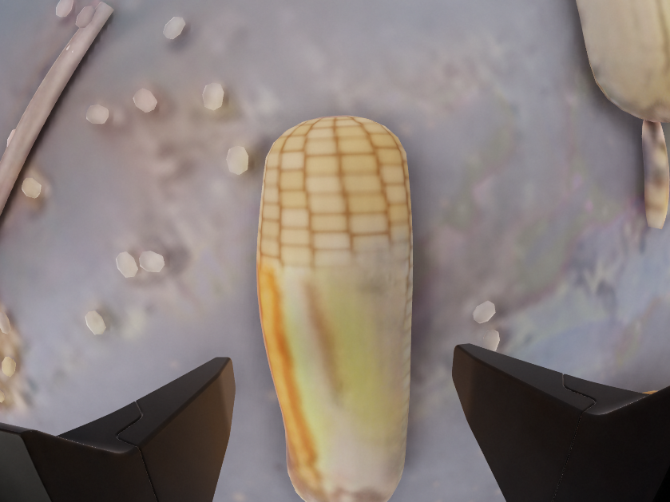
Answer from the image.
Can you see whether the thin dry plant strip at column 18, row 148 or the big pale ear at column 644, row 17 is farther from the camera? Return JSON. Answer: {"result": "thin dry plant strip"}
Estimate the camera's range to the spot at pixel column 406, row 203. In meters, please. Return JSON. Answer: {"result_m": 0.108}
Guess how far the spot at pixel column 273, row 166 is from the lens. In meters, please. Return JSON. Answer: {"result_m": 0.106}
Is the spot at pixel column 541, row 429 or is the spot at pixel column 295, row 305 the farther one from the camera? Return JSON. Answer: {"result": "spot at pixel column 295, row 305"}
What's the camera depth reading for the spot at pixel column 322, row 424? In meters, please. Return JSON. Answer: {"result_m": 0.111}
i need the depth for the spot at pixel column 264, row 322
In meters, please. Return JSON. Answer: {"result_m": 0.114}
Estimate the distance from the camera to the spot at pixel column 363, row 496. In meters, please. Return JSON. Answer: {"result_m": 0.117}
